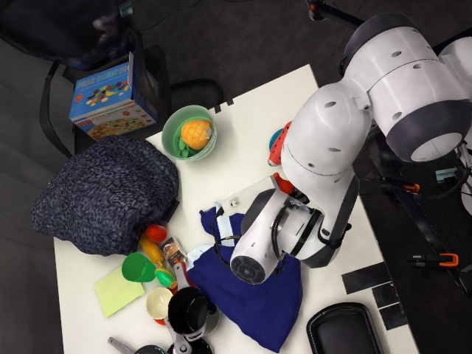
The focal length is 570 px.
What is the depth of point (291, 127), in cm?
83.6
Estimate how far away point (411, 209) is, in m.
1.40
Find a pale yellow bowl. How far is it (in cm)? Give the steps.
Location: (159, 311)
Edges: (154, 318), (162, 287)
Size in the image = √((162 − 154)² + (318 − 287)²) = 32 px
Actual size ≈ 8.1 cm
Distance = focal length × actual size ÷ size in the image = 570 × 8.1 ÷ 32 = 144.3 cm
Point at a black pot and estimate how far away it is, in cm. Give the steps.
Location: (204, 316)
Edges: (168, 319), (201, 290)
Size in the image = √((201 − 168)² + (319 − 290)²) = 44 px
Actual size ≈ 11.2 cm
Distance = focal length × actual size ÷ size in the image = 570 × 11.2 ÷ 44 = 145.1 cm
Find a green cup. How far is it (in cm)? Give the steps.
Location: (141, 273)
Edges: (139, 253), (139, 282)
Size in the image = 282 − 253 = 29 px
Actual size ≈ 8.0 cm
Distance = focal length × actual size ÷ size in the image = 570 × 8.0 ÷ 29 = 157.2 cm
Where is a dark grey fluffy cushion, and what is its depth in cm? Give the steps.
Location: (102, 189)
Edges: (73, 243), (152, 144)
Size in the image = √((152 − 73)² + (243 − 144)²) = 127 px
Actual size ≈ 36.4 cm
Distance = focal length × actual size ÷ size in the image = 570 × 36.4 ÷ 127 = 163.4 cm
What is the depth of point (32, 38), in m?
2.23
